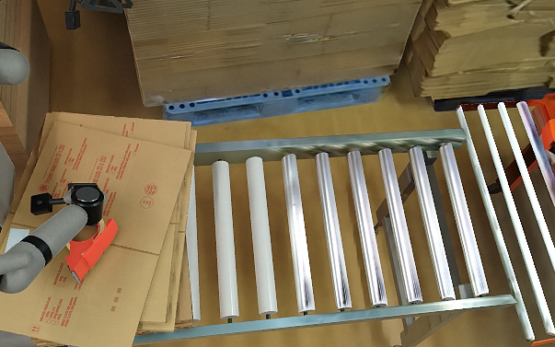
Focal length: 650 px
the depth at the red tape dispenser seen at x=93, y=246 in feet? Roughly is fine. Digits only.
5
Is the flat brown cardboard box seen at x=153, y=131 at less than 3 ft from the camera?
nope
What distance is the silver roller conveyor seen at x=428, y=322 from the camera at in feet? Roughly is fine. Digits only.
7
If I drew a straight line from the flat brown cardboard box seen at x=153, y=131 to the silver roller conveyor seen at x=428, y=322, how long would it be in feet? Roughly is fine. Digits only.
4
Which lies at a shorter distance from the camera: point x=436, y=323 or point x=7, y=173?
point x=7, y=173
